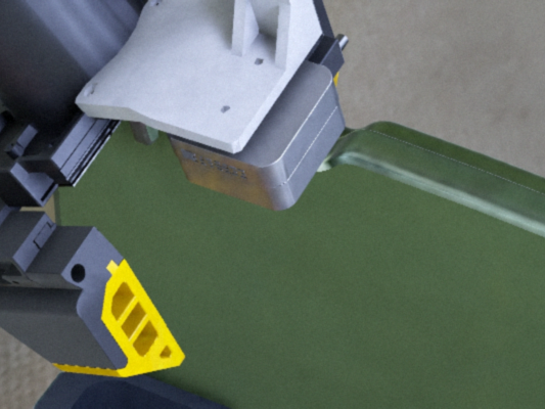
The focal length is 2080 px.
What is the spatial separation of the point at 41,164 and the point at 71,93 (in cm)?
2.6

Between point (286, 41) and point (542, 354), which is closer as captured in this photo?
point (286, 41)

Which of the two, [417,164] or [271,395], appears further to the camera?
[271,395]

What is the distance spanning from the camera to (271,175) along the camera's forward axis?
0.618 metres

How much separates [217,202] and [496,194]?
13.1 cm

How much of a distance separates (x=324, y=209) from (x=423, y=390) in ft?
0.334

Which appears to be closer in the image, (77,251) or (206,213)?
(77,251)

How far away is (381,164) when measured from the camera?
2.635ft

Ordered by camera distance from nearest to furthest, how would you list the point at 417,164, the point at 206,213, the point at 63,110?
1. the point at 63,110
2. the point at 417,164
3. the point at 206,213

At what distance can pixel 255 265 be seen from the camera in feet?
2.894

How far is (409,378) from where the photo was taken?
884 mm

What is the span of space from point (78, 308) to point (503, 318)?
0.762ft

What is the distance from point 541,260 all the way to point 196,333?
20.3 cm

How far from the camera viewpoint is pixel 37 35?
0.650 meters

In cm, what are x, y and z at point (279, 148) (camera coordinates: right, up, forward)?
(0.2, 1.7, 61.8)

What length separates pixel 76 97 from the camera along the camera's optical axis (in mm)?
663

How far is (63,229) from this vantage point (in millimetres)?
667

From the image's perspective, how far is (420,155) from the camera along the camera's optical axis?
0.806 metres

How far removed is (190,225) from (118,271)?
8.75 inches

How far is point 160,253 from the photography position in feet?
2.984

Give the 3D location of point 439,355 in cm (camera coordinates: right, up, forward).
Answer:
(6.9, -6.3, 86.3)

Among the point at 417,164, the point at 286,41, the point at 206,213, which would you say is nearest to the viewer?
the point at 286,41

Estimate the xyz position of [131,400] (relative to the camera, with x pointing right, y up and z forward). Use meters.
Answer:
(-0.067, -0.092, 0.980)
